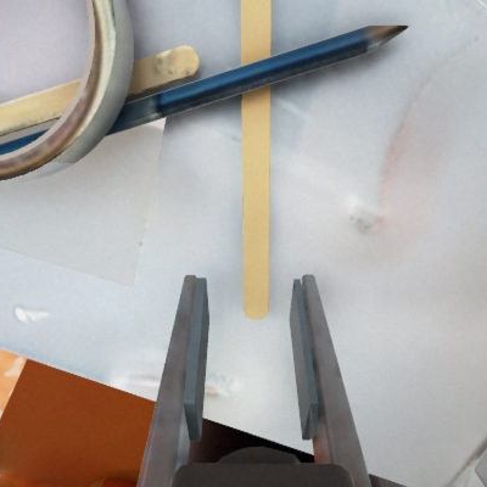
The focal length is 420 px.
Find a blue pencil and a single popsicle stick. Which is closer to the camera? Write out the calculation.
Blue pencil: at (266, 72), depth ≈ 12.9 cm
Single popsicle stick: at (253, 290), depth ≈ 15.9 cm
Depths: 12.9 < 15.9
Answer: blue pencil
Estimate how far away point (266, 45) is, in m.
0.134
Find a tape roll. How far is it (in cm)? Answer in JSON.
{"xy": [94, 110], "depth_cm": 11.6}
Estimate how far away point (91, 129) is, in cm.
12.1
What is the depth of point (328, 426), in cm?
9.7
